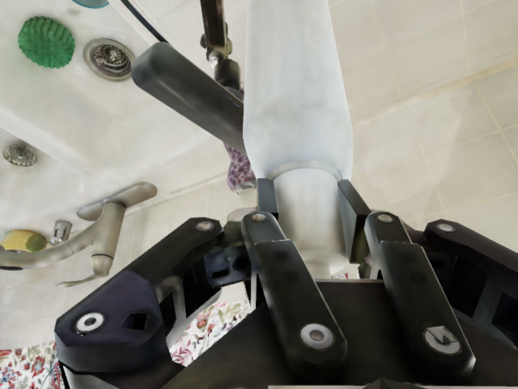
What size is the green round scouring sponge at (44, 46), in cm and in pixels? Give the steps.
True span ≈ 9.8 cm
Endpoints: (36, 63), (57, 21)
Span in the image = √((57 − 36)² + (63 − 21)²) = 47 px
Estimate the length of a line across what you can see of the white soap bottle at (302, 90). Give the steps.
True span ≈ 4.4 cm
Endpoints: (244, 90), (344, 90)
Span in the image = 344 − 244 = 100 px
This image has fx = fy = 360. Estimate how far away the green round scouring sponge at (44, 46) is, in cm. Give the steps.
Distance = focal length × true span / span in the image = 360 × 9.8 / 47 = 75.1 cm
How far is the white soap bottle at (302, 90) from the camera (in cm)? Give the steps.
Distance = focal length × true span / span in the image = 360 × 4.4 / 100 = 15.8 cm
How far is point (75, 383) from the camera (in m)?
0.075
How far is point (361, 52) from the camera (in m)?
0.575
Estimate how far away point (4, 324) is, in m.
1.007
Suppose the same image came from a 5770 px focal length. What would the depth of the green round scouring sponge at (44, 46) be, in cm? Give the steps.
Distance = focal length × true span / span in the image = 5770 × 9.8 / 47 = 1203.1 cm
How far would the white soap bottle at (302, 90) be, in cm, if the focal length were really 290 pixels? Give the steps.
Distance = focal length × true span / span in the image = 290 × 4.4 / 100 = 12.8 cm
